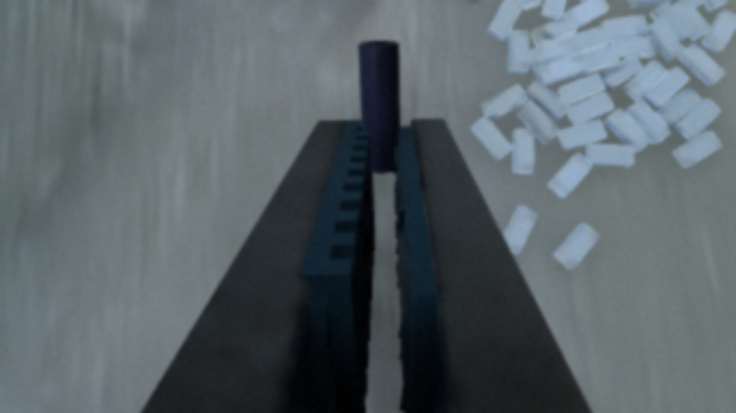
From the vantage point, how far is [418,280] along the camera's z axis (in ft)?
0.113

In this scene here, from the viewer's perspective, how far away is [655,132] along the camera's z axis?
0.111 metres

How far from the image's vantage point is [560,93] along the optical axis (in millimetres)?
115

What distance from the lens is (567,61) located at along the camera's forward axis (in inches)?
4.45

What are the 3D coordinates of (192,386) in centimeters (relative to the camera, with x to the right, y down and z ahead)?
(-1.0, 1.0, 2.7)

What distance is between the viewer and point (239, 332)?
30 mm

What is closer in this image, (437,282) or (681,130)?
(437,282)

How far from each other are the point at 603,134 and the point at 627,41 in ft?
0.099

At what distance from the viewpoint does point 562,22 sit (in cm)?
11.3

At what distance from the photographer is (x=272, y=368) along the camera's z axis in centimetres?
2.7

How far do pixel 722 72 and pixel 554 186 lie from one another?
6.3 cm

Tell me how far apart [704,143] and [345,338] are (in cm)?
12.6

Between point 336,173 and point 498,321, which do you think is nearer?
point 498,321

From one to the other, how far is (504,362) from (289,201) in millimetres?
27

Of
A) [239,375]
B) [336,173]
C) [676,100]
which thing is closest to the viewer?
[239,375]

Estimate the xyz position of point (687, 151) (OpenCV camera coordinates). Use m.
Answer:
(0.092, -0.016, 0.111)

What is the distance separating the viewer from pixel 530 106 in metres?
0.114

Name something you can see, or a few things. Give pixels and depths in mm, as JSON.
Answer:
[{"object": "dark navy sleeve", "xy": [377, 65], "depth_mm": 58}]
